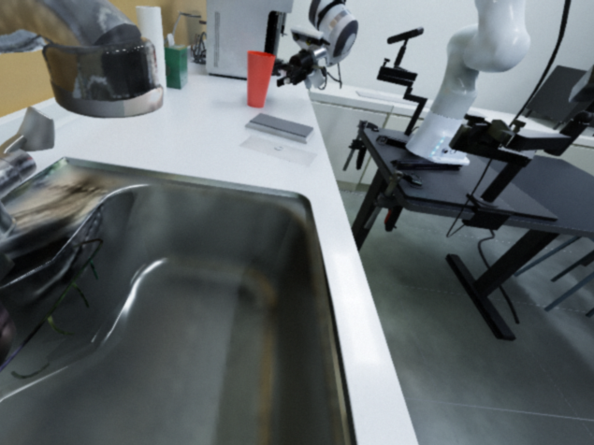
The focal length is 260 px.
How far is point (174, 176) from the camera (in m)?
0.485
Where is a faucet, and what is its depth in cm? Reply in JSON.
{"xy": [117, 55], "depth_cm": 14.1}
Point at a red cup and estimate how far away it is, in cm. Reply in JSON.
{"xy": [258, 73], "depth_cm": 78.6}
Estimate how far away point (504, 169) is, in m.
0.728
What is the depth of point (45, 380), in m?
0.380
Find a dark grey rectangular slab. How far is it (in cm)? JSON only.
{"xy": [298, 132], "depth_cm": 67.5}
